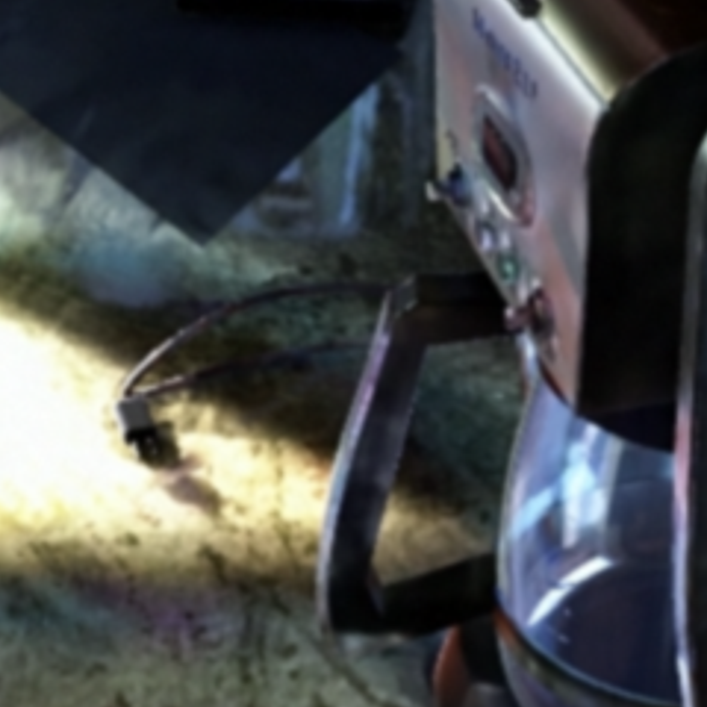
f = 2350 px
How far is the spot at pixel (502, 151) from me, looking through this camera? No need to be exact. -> About 77 cm
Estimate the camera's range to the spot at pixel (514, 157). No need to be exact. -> About 76 cm
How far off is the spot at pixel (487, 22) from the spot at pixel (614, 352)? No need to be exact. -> About 12 cm
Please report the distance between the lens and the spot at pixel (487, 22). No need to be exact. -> About 77 cm
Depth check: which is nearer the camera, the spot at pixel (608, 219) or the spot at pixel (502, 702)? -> The spot at pixel (608, 219)
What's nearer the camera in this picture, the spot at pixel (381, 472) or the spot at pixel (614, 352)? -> The spot at pixel (614, 352)
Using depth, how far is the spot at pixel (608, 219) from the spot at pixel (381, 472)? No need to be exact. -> About 19 cm
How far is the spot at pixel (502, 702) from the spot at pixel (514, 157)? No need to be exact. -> About 25 cm
